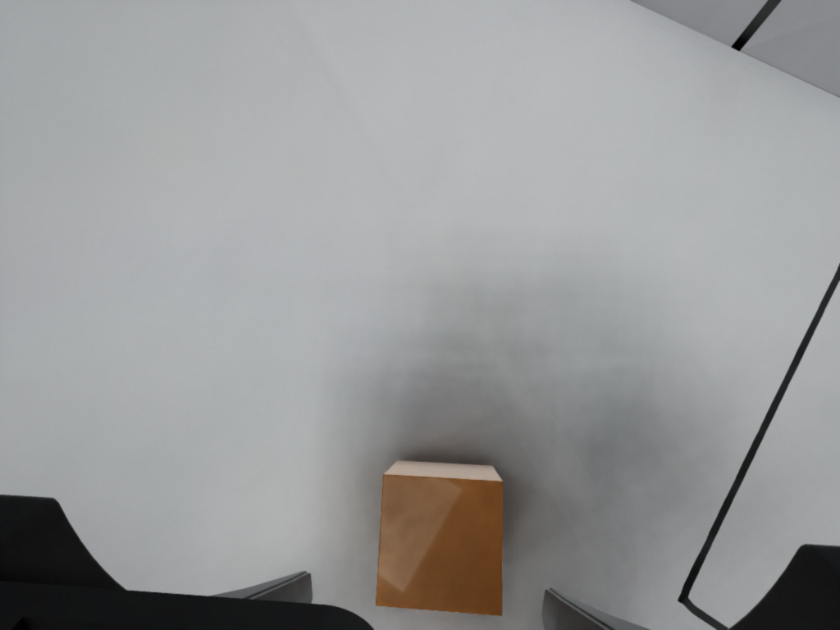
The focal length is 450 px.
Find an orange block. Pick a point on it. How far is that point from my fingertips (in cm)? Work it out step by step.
Where the fingertips would meet: at (425, 591), depth ≈ 14.4 cm
Orange block: at (450, 536), depth ≈ 14.5 cm
Ahead = object depth − fingertip depth = 14.5 − 14.4 = 0.1 cm
Right of the fingertips ≈ 0.8 cm
Down from the fingertips ≈ -1.7 cm
Total distance = √(ahead² + right² + down²) = √(0.1² + 0.8² + (-1.7)²) = 1.9 cm
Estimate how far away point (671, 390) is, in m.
0.187
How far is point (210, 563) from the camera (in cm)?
18.6
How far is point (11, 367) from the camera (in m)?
0.210
